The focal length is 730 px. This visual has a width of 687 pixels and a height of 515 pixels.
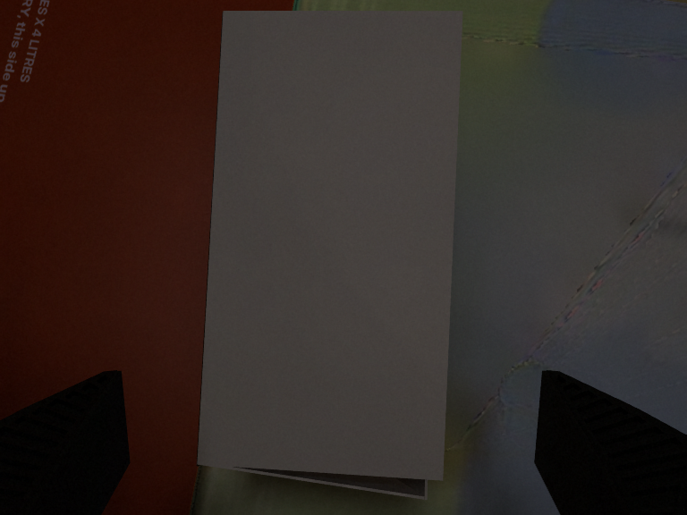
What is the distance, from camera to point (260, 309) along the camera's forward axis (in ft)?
0.89

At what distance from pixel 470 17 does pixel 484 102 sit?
5.4cm

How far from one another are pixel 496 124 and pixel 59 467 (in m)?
0.33

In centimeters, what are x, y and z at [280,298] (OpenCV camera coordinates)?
(-2.3, 1.5, 27.0)

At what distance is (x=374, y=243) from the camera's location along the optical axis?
0.27m

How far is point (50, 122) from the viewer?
1.350 ft

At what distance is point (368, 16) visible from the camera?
0.28 m

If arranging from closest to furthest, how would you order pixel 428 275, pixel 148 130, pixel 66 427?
pixel 66 427
pixel 428 275
pixel 148 130

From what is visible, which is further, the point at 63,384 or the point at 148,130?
the point at 148,130

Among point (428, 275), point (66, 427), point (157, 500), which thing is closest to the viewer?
point (66, 427)

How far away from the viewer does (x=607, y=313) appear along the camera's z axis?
40.1 cm

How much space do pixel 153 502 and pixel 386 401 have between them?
0.18m

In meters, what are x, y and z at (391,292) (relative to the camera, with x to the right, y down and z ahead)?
(0.017, 0.013, 0.266)

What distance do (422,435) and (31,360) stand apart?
23.3cm

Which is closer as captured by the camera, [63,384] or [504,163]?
[63,384]

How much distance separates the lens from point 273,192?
27.6 centimetres

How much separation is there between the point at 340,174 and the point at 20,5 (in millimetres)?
265

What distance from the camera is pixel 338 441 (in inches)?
10.22

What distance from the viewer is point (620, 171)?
0.42 metres

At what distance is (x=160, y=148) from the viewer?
0.41 metres

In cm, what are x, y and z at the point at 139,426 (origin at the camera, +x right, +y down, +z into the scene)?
(-10.7, 8.8, 38.3)

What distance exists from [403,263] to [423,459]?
2.74 inches

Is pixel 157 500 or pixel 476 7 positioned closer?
pixel 157 500
